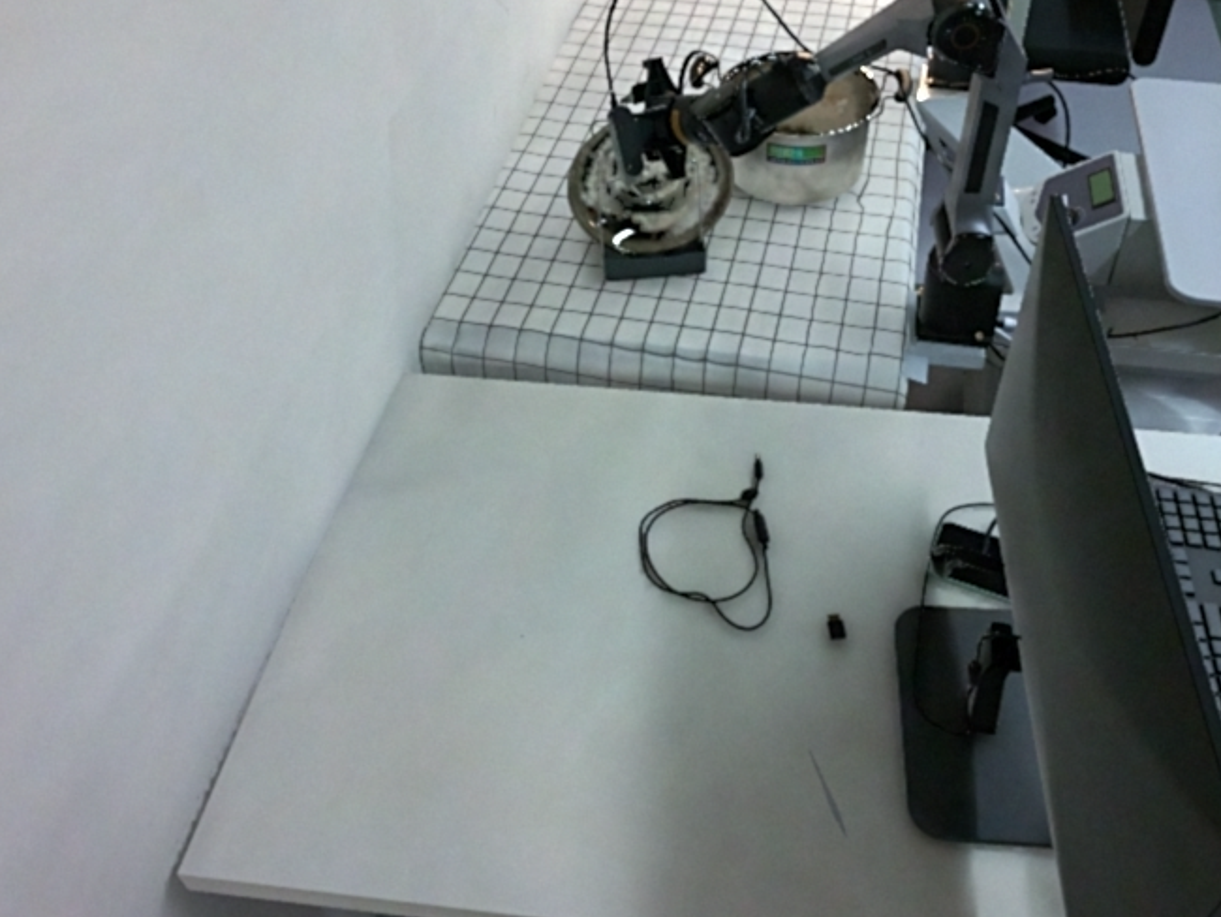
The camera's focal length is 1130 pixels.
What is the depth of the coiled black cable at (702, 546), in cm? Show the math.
Real size ≈ 13.4 cm
Edge pixels: (640, 552), (770, 540)
Size in pixels = √((770 − 640)² + (552 − 540)²) = 131 px
Depth = focal length × real size ÷ size in pixels = 1130 × 13.4 ÷ 131 = 115.6 cm
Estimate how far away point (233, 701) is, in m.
1.04
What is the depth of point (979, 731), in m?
1.01
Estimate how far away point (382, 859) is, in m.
0.95
